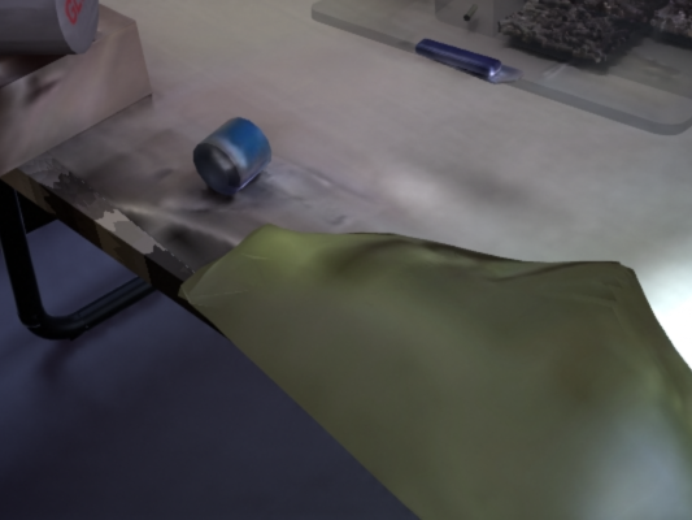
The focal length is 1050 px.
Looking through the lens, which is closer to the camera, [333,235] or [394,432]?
[394,432]

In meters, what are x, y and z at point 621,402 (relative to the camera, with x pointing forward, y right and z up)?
(0.199, 0.052, -0.027)

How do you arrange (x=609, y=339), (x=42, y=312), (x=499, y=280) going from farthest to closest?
1. (x=42, y=312)
2. (x=499, y=280)
3. (x=609, y=339)

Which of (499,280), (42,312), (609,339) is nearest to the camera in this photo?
(609,339)

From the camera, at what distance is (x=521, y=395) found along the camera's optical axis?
20.6cm

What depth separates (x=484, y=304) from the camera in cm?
21.9

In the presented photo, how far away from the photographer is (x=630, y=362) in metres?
0.20

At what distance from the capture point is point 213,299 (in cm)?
24.9

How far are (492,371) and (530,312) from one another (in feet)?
0.05

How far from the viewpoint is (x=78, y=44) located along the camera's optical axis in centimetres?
30.7

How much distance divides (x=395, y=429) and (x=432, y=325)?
0.02 metres

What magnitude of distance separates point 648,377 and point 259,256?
9.3cm

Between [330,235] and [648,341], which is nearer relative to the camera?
[648,341]

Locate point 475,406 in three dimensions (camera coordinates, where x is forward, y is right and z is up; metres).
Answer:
(0.207, 0.026, -0.029)

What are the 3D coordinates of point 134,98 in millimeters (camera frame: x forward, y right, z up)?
(343, -69, 53)

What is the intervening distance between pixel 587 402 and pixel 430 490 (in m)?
0.04

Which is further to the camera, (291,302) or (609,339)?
(291,302)

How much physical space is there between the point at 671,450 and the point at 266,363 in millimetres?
88

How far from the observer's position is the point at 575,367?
205mm

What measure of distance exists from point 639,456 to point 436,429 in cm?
3.9

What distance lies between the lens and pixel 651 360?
8.07 inches

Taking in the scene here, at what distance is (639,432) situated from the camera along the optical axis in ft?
0.64

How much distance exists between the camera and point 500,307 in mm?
218
